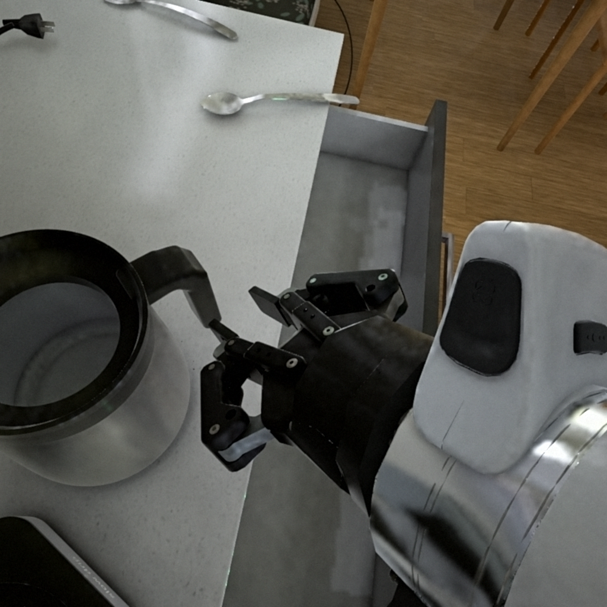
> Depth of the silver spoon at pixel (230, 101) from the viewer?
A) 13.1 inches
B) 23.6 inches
B
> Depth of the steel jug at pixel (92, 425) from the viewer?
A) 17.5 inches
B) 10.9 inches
B
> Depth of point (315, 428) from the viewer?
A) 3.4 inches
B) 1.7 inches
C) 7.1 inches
C
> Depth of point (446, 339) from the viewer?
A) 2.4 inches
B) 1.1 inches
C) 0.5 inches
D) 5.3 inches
D
